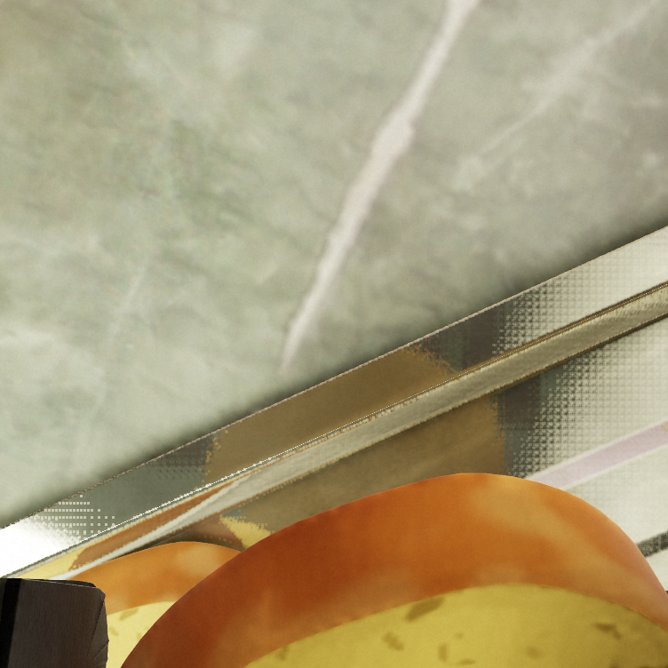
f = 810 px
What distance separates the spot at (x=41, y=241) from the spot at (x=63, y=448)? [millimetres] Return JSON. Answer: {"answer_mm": 46}
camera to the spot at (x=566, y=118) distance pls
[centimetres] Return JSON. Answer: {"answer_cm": 16.5}
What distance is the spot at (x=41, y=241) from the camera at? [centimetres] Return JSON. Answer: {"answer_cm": 17.2}
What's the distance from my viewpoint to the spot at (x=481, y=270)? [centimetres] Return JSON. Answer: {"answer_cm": 17.0}
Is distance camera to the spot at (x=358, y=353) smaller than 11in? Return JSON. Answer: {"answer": true}
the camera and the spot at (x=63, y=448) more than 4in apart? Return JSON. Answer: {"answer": true}
